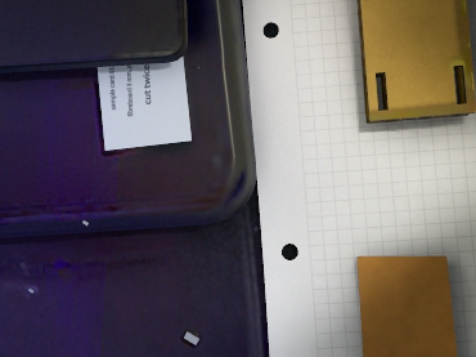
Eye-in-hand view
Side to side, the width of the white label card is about 30 millimetres.
